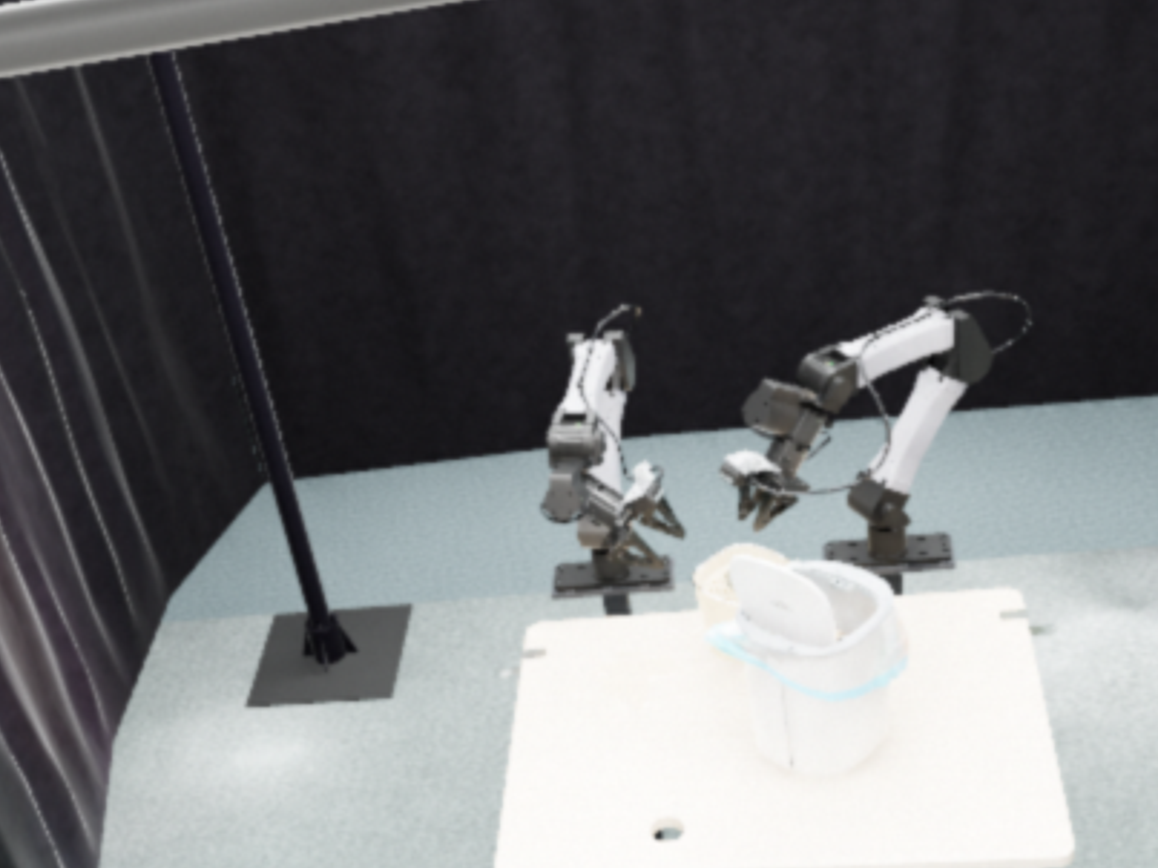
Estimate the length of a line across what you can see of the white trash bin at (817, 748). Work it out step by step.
Real size ≈ 19.8 cm
Opposite edges: (753, 715), (884, 736)
Apparent size = sqrt((884 - 753)^2 + (736 - 715)^2) = 133 px
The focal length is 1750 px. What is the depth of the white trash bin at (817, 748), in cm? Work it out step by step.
Distance from the camera = focal length * real size / apparent size = 1750 * 19.8 / 133 = 260.5 cm
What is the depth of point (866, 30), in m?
3.831
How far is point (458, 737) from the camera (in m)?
3.810
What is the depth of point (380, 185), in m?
4.201
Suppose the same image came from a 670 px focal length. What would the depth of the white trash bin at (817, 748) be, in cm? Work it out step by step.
Distance from the camera = focal length * real size / apparent size = 670 * 19.8 / 133 = 99.7 cm
